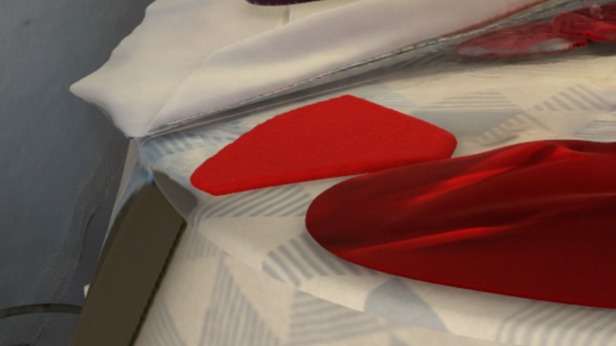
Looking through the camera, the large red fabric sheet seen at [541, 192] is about 4.1 feet away.
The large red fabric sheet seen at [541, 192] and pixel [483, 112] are 0.5 feet apart.
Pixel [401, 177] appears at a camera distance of 4.3 feet.
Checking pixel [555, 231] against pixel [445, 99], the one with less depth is pixel [555, 231].
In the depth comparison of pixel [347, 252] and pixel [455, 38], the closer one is pixel [347, 252].
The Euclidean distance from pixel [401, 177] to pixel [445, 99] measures 0.4 feet.
